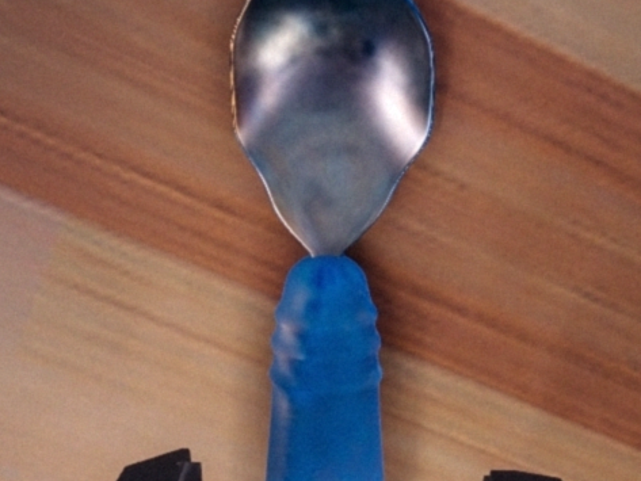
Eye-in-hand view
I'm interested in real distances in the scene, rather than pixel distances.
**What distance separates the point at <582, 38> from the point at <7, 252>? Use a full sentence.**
In the real scene, the point at <582, 38> and the point at <7, 252> are separated by 10.3 cm, point to point.

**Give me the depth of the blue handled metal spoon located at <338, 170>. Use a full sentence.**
From where the picture was taken, the blue handled metal spoon located at <338, 170> is about 13.8 cm away.

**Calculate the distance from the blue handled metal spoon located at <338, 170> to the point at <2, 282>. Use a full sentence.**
The segment joining the blue handled metal spoon located at <338, 170> and the point at <2, 282> has a length of 6.3 cm.

